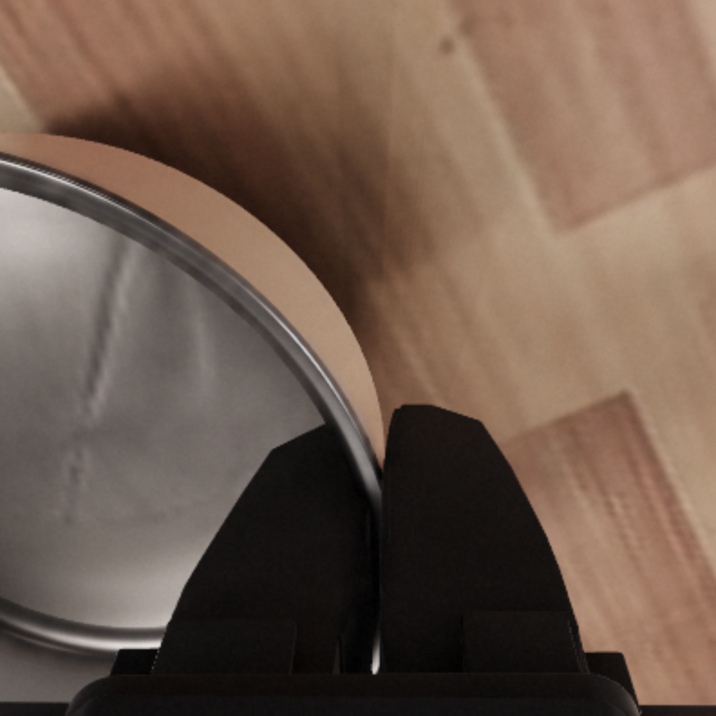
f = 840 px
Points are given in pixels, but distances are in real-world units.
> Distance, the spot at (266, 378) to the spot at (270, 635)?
5.0cm
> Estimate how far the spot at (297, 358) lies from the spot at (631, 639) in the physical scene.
11.7cm
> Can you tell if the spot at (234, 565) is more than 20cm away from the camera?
nope
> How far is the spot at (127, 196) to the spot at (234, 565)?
4.0cm
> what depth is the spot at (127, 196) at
9.0cm
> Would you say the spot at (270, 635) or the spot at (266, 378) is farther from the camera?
the spot at (266, 378)
